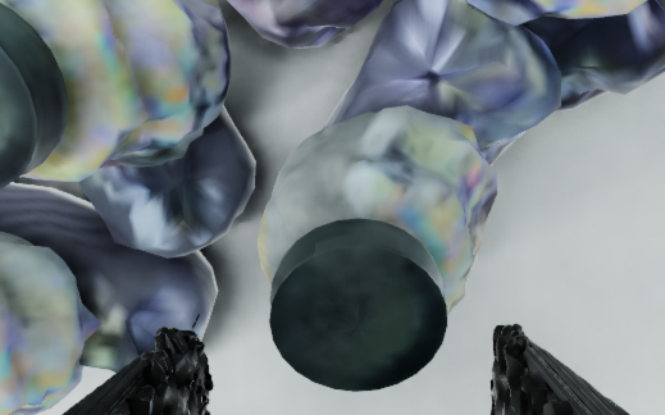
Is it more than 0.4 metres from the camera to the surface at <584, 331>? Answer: No.
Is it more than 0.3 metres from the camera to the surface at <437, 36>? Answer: No.
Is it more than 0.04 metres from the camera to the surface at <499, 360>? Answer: Yes.
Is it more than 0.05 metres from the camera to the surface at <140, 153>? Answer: Yes.
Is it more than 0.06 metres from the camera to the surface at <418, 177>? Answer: Yes.
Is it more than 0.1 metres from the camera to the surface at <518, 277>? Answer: Yes.
